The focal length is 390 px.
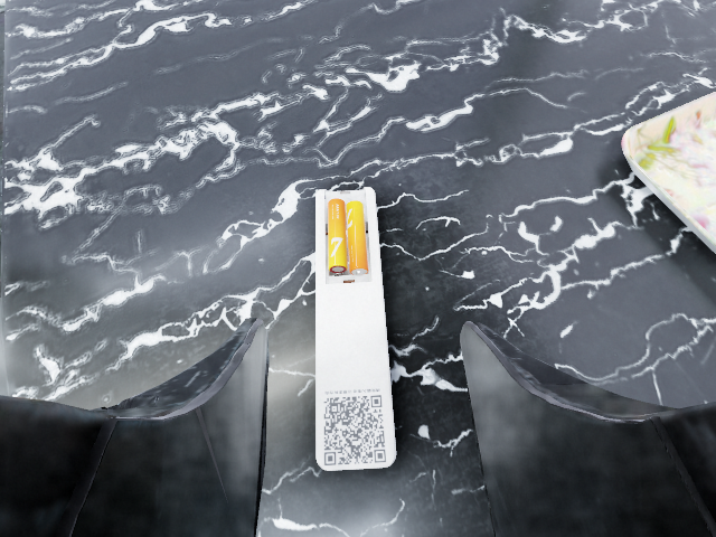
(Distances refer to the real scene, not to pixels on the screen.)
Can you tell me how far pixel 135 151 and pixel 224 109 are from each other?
7.0cm

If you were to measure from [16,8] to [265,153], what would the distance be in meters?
0.304

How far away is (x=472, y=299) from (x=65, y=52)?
38.2cm

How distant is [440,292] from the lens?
0.223 metres

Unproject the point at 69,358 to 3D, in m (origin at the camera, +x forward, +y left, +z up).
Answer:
(0.210, 0.155, -0.049)

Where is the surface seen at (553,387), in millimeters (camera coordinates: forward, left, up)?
(80, -40, -24)

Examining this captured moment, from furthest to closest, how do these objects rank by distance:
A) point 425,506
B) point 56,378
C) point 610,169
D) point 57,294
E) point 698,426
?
point 610,169, point 57,294, point 56,378, point 425,506, point 698,426

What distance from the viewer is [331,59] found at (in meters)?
0.315

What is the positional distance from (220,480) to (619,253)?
0.244 meters

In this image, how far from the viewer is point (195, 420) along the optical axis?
68 mm

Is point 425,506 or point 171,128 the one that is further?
point 171,128

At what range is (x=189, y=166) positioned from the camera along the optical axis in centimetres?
26.8

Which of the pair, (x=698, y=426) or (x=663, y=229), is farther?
(x=663, y=229)

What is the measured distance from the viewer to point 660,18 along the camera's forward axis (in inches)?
13.03

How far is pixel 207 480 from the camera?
0.074 meters

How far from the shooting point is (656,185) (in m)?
0.232

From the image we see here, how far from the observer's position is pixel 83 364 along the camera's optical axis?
208mm
